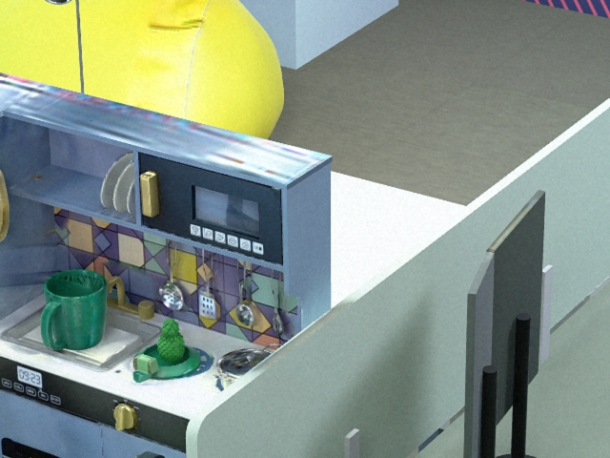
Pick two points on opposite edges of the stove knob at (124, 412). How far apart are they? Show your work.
Actual size ≈ 4.0 cm
Endpoints: (123, 403), (127, 428)
Apparent size = √((127 - 123)² + (428 - 403)²) = 25 px
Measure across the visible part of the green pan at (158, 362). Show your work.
Actual size ≈ 10.9 cm
Endpoints: (133, 364), (201, 359)
Apparent size = √((201 - 133)² + (364 - 359)²) = 68 px
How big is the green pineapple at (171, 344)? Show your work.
Actual size ≈ 6.8 cm
Endpoints: (171, 318), (171, 361)
Apparent size = 361 - 318 = 43 px
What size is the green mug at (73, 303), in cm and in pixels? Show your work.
Actual size ≈ 12.8 cm
Endpoints: (73, 270), (73, 350)
Apparent size = 350 - 270 = 80 px
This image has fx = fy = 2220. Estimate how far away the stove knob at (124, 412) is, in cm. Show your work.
Depth = focal length × actual size / apparent size = 2220 × 4.0 / 25 = 355.2 cm
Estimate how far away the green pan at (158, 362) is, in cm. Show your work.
Depth = focal length × actual size / apparent size = 2220 × 10.9 / 68 = 355.9 cm
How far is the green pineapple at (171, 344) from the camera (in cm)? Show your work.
Depth = focal length × actual size / apparent size = 2220 × 6.8 / 43 = 351.1 cm
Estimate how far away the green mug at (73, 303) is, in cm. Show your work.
Depth = focal length × actual size / apparent size = 2220 × 12.8 / 80 = 355.2 cm
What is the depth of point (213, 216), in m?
3.271
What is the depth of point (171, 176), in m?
3.275
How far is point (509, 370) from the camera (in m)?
3.539
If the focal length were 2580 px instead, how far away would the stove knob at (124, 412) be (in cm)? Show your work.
Depth = focal length × actual size / apparent size = 2580 × 4.0 / 25 = 412.8 cm
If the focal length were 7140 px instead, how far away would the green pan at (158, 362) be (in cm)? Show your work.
Depth = focal length × actual size / apparent size = 7140 × 10.9 / 68 = 1144.5 cm
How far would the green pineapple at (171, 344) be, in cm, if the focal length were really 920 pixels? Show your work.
Depth = focal length × actual size / apparent size = 920 × 6.8 / 43 = 145.5 cm
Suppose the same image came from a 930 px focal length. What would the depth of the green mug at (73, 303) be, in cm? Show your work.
Depth = focal length × actual size / apparent size = 930 × 12.8 / 80 = 148.8 cm
